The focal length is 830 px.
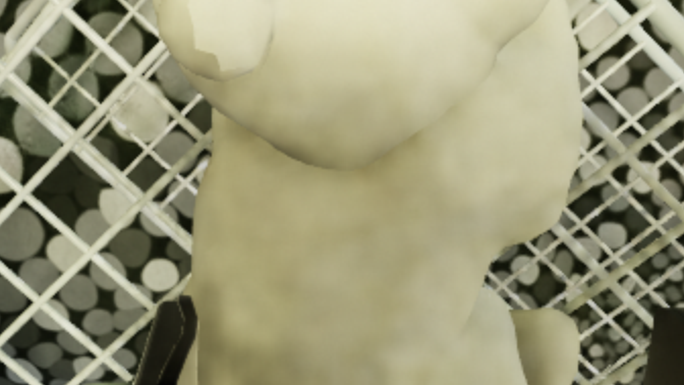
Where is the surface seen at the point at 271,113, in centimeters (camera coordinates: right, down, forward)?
(-1.3, -1.4, 14.9)

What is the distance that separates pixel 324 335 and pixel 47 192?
495 millimetres

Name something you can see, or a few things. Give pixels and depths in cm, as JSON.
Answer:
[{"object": "white wire shelf rack", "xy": [654, 51], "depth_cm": 40.7}]

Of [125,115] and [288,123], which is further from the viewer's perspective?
[125,115]

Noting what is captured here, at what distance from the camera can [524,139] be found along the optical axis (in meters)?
0.17

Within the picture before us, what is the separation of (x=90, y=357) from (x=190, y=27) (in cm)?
56.6

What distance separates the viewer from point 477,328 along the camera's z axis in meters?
0.20

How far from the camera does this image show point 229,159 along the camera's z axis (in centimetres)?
17.5

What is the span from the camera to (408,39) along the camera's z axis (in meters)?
0.15

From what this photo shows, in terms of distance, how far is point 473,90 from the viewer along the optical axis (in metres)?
0.16

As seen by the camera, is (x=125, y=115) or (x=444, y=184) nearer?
(x=444, y=184)

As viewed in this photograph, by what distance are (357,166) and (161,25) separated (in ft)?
0.16

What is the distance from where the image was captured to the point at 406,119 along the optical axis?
15.7cm

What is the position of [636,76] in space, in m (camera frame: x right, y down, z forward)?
(0.193, -0.076, 0.556)

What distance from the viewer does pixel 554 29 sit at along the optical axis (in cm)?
19.3

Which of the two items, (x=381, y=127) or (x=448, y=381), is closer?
(x=381, y=127)

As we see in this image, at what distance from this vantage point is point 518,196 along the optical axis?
0.558ft

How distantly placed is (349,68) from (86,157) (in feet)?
1.08
